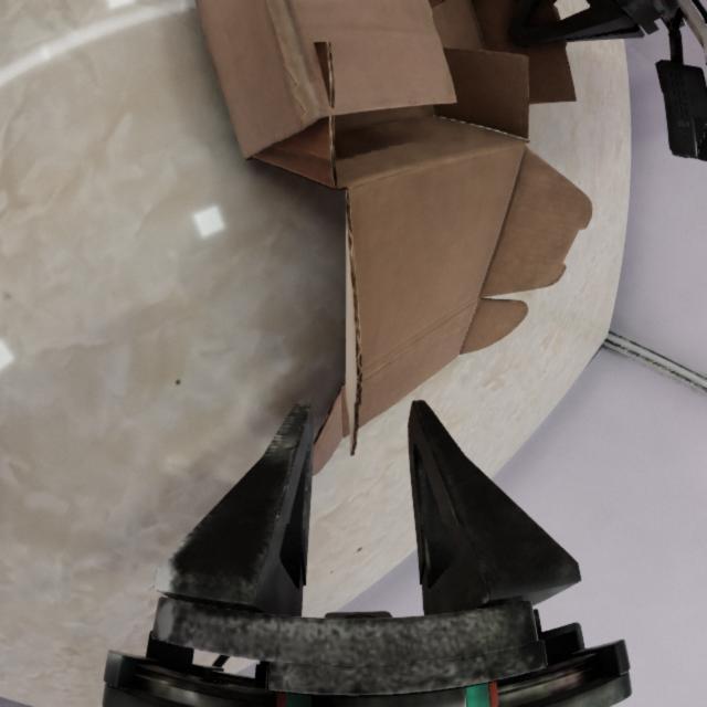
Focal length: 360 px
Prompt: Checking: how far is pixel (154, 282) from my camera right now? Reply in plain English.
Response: The depth is 13.1 centimetres.

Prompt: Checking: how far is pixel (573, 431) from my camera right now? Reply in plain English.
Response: The depth is 54.9 centimetres.

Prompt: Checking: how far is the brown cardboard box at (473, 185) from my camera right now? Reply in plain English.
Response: The depth is 12.7 centimetres.

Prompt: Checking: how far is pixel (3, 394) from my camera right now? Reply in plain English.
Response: The depth is 10.2 centimetres.

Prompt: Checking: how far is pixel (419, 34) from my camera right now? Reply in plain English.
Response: The depth is 8.3 centimetres.

